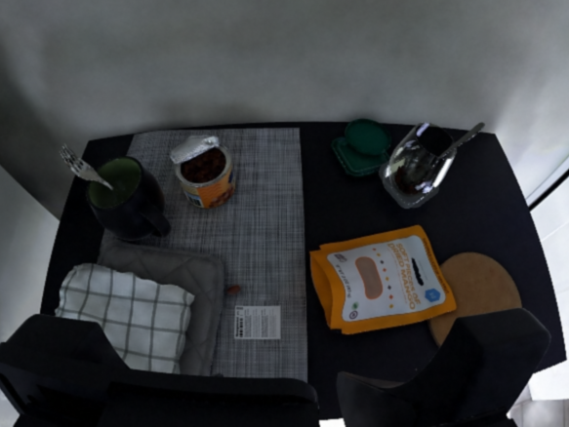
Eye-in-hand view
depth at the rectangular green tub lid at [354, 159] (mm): 519
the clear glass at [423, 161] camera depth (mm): 384
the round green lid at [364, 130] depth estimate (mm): 545
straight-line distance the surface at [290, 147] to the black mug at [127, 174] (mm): 275
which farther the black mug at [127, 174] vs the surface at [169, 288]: black mug at [127, 174]
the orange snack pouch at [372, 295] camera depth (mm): 368
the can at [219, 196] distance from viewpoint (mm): 455
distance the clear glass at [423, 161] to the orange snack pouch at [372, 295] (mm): 190
